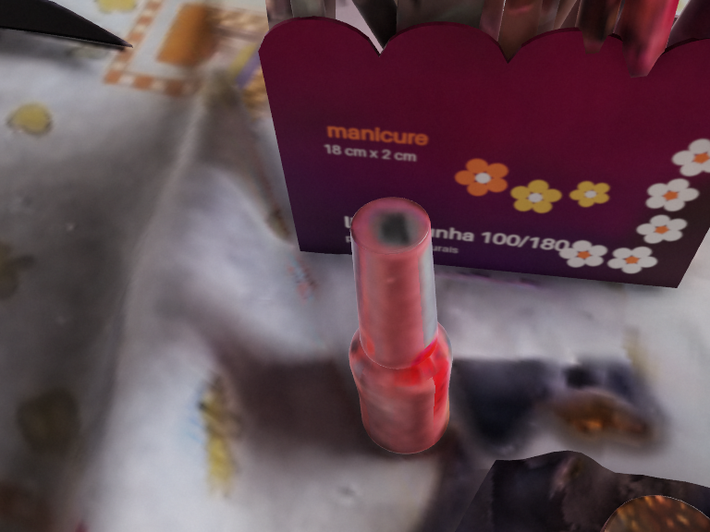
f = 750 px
Looking at the pink polish bottle at pixel (413, 401) and pixel (640, 8), what sits nearer the lens is pixel (640, 8).
The segment joining the pink polish bottle at pixel (413, 401) and pixel (503, 151) has a length of 0.061 m.
The estimated depth of pixel (334, 12) from the camera is 0.165 m.
Pixel (646, 516) lies at roughly 0.151 m from the camera.
